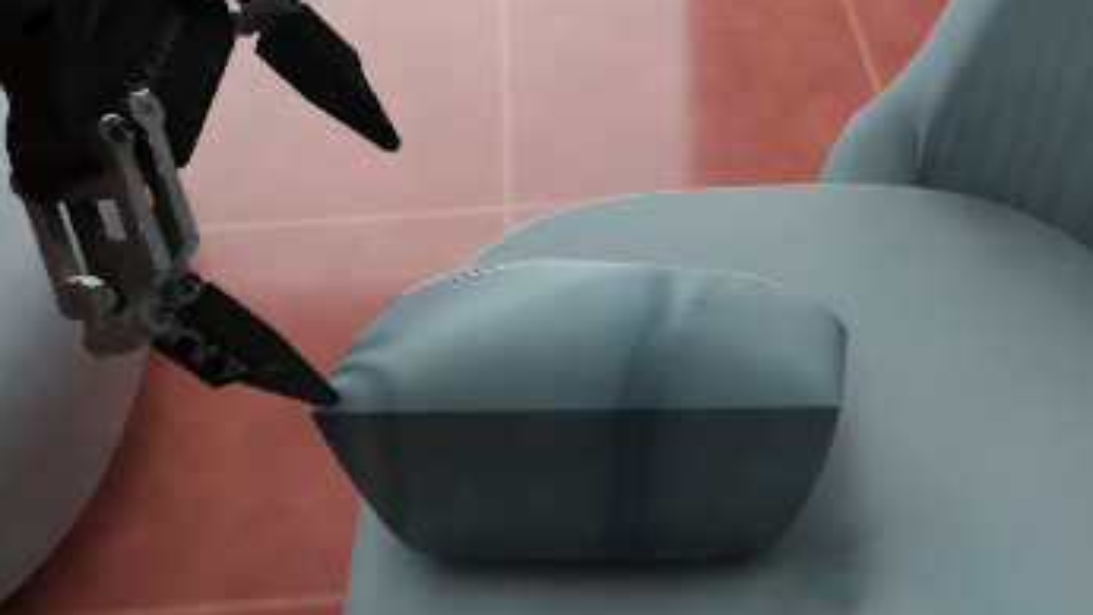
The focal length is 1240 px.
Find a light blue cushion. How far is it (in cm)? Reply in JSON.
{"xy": [613, 426], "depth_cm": 38.3}
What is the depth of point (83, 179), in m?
0.305
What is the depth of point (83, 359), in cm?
94.6
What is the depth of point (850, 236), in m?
0.556
